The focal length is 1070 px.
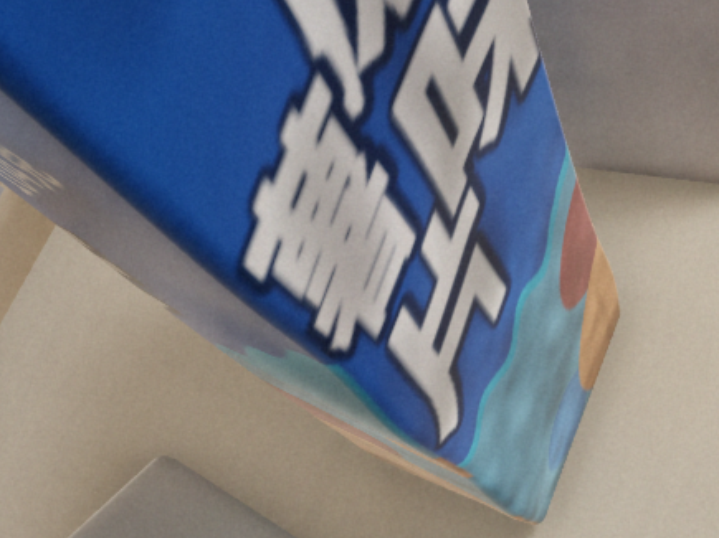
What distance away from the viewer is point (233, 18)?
11.0 centimetres

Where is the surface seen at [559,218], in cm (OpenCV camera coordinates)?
(4.1, -1.0, 22.1)

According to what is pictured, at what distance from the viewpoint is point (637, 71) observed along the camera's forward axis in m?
0.264

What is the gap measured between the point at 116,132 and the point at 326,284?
48 millimetres

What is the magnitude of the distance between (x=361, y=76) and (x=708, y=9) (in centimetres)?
12.8

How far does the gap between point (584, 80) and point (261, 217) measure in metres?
0.172

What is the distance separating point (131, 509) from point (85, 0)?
0.222 m

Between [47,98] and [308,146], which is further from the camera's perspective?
[308,146]

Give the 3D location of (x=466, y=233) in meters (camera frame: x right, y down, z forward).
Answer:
(0.018, -0.006, 0.180)

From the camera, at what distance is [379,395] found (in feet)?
0.543

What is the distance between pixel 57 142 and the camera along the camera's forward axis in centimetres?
9.9

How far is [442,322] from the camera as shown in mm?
179

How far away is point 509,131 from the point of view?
18.5 cm

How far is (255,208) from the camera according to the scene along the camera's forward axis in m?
0.122

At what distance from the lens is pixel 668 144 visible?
29.1cm
